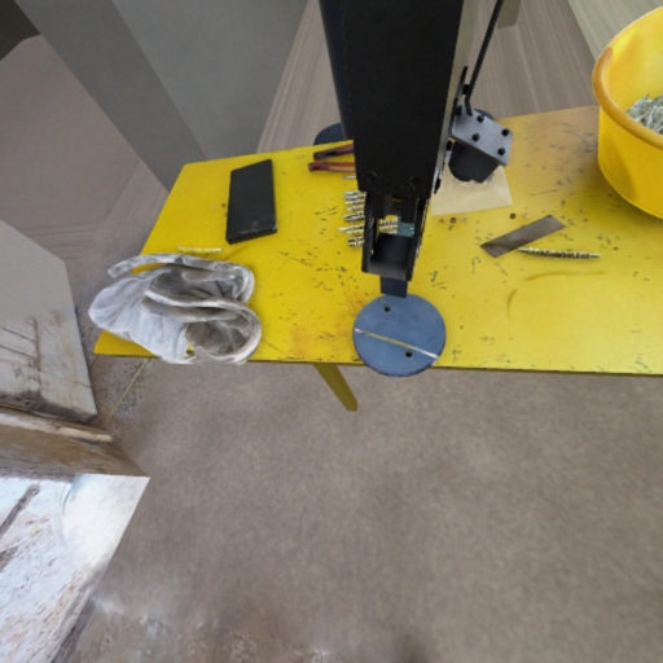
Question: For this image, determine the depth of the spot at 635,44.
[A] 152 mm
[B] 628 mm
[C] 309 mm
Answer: C

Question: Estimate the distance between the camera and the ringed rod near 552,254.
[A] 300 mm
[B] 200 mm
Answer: A

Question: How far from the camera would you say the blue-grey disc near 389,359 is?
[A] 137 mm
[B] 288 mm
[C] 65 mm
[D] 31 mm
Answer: B

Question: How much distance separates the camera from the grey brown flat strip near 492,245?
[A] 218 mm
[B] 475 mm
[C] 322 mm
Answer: C

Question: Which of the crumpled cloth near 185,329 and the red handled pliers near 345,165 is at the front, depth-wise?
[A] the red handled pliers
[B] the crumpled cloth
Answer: B

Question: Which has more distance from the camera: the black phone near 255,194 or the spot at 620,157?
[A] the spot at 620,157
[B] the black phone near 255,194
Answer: B

